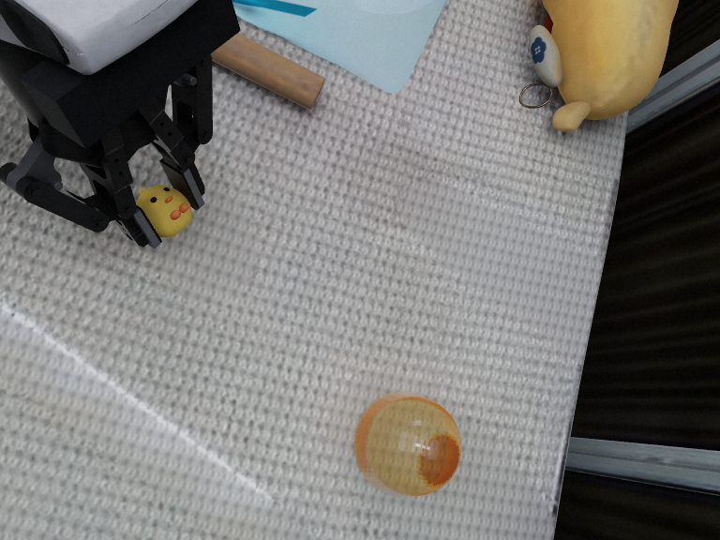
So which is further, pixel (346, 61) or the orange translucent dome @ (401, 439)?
pixel (346, 61)
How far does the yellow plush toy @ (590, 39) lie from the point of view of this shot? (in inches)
around 21.0 inches
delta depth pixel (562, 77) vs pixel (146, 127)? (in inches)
around 7.9 inches
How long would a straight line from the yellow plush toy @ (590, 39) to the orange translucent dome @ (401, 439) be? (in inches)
around 14.5 inches
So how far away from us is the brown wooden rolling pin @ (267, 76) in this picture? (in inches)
around 19.5 inches
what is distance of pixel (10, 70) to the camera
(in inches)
around 11.0 inches
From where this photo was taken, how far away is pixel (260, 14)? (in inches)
around 20.6 inches
